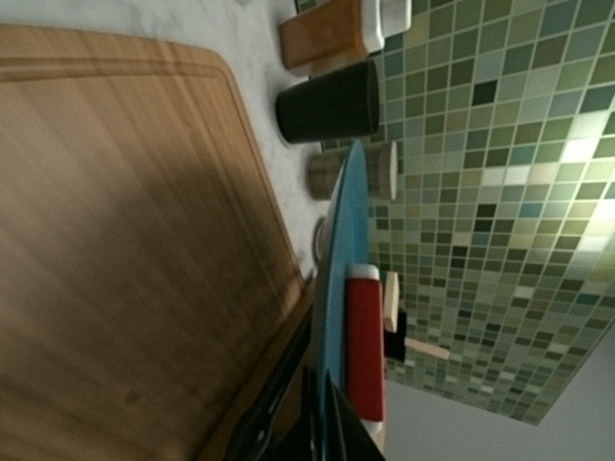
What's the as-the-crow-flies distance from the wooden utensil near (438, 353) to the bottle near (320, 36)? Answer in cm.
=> Roughly 75.2 cm.
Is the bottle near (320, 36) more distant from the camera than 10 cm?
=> yes
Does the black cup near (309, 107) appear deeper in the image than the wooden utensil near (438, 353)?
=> no
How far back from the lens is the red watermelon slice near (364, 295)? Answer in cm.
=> 18.5 cm or so.
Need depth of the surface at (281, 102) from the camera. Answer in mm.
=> Maybe 318 mm.
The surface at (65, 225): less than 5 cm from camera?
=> no
